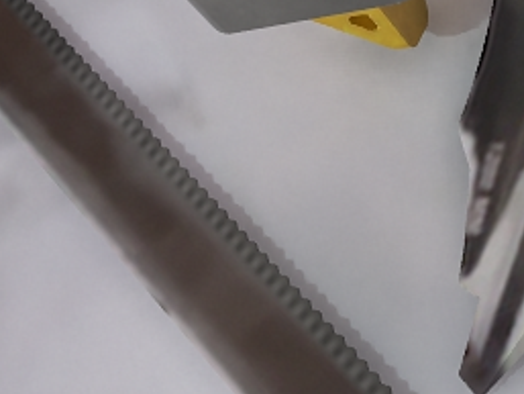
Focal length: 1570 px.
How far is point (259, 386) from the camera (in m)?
0.340
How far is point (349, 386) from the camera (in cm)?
33.0
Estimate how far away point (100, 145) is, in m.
0.382
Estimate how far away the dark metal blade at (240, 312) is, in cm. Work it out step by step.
Real size ≈ 2.5 cm
Edges: (199, 351), (281, 274)
Apparent size = √((281 − 199)² + (351 − 274)²) = 112 px
Depth = focal length × real size ÷ apparent size = 1570 × 2.5 ÷ 112 = 35.0 cm
